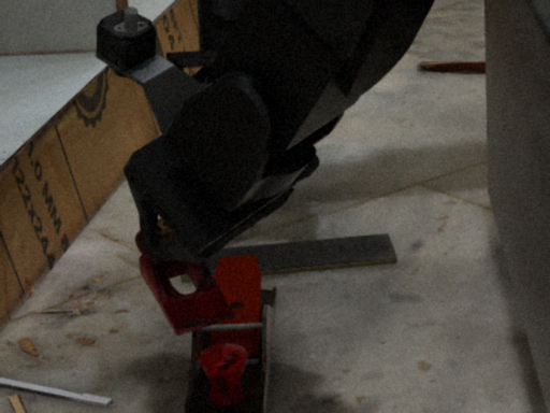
shallower of the wood chip seen at (x=29, y=346) and the wooden stick seen at (x=433, y=65): The wood chip.
camera range to the white thin stick seen at (x=6, y=383): 89 centimeters.
Euclidean the wooden stick seen at (x=433, y=65)–the red lever cap seen at (x=210, y=297): 77 centimeters.
